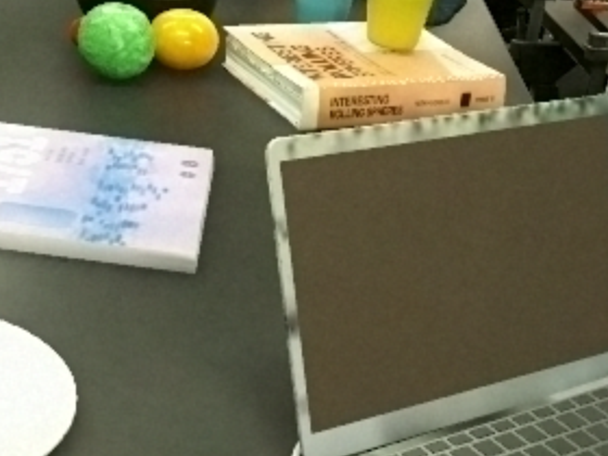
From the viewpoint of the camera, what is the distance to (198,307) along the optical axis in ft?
3.441

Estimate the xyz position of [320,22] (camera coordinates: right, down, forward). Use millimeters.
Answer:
(19, -240, 1651)

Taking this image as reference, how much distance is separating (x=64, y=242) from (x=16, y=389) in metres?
0.201

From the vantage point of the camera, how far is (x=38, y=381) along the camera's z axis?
91.1cm

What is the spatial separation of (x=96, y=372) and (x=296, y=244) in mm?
190

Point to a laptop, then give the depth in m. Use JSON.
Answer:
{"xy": [422, 226], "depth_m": 0.906}

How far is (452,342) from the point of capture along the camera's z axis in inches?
36.56

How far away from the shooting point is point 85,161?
1217 mm

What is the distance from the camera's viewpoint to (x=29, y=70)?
4.738ft

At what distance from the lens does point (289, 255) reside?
2.772 ft

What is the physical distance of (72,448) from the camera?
34.12 inches

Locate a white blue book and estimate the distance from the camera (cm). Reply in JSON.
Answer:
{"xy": [120, 179], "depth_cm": 119.5}

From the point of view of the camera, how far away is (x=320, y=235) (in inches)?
33.76

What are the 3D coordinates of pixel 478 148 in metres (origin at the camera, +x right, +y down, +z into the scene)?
(0.114, -0.052, 0.932)

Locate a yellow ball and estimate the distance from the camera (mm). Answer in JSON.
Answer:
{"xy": [194, 40], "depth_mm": 1479}

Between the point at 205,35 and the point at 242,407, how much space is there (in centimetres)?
64.0
